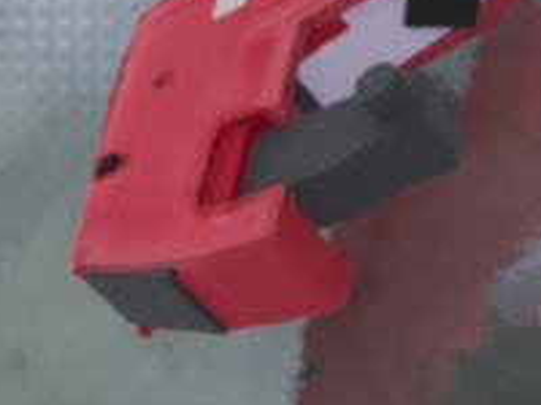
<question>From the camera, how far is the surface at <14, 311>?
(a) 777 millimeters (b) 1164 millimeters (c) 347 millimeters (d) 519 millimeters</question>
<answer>(a)</answer>
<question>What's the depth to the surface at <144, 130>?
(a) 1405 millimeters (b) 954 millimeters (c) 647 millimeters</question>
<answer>(c)</answer>
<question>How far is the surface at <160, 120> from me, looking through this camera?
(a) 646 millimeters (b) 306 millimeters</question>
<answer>(a)</answer>
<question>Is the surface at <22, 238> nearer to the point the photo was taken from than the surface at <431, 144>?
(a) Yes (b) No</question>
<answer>(b)</answer>
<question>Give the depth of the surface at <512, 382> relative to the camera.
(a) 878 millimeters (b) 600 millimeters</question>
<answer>(b)</answer>
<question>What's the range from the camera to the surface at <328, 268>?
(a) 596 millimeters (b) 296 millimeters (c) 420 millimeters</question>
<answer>(a)</answer>
